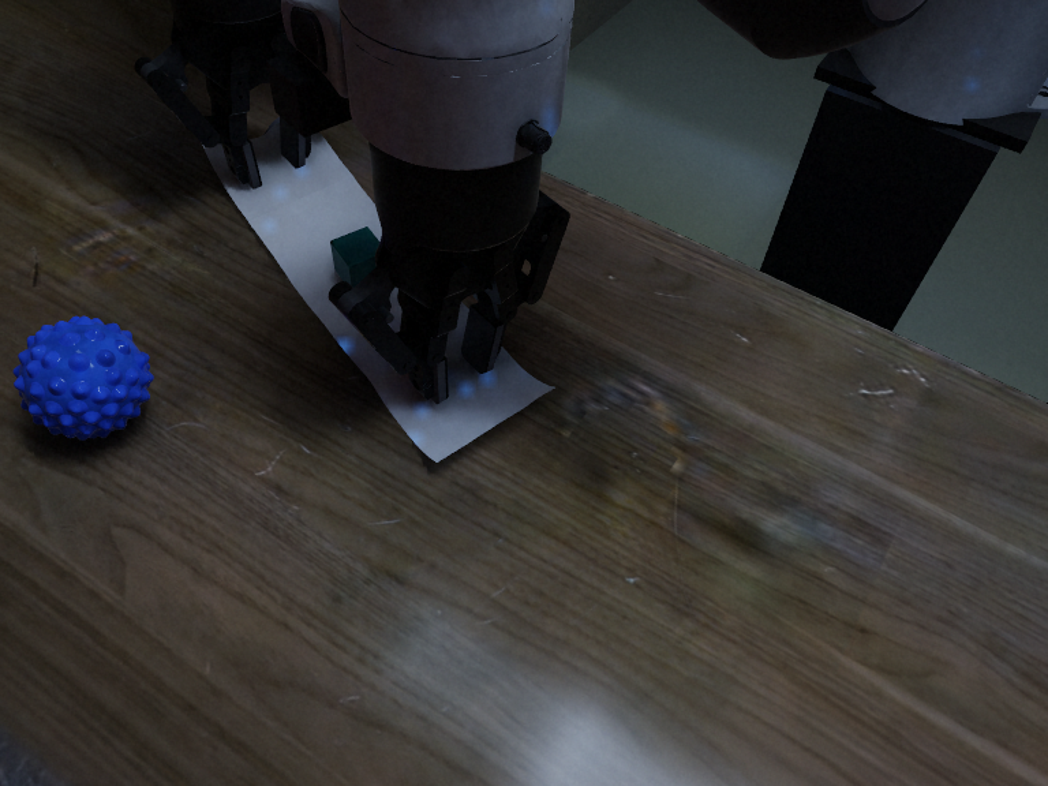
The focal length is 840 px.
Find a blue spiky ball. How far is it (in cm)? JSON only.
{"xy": [86, 399], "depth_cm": 41.2}
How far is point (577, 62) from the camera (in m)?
2.259
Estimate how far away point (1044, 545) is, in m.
0.437
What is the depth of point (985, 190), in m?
1.997
